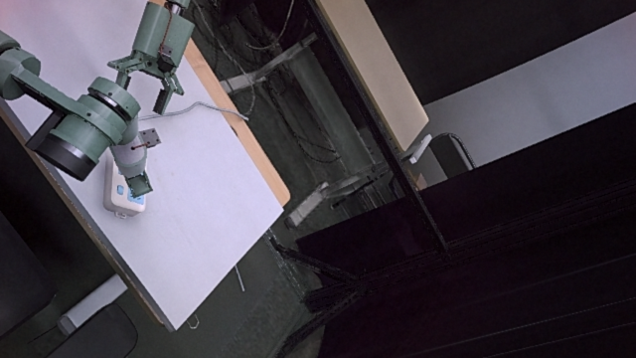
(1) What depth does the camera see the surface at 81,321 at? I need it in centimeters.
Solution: 135 cm.
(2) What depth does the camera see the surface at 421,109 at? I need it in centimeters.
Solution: 250 cm.
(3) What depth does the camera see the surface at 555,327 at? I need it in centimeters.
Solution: 142 cm.
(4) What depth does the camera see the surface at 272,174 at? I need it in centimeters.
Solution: 136 cm.
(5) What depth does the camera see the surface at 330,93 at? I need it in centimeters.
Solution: 252 cm.
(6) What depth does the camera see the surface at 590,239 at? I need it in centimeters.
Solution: 173 cm.
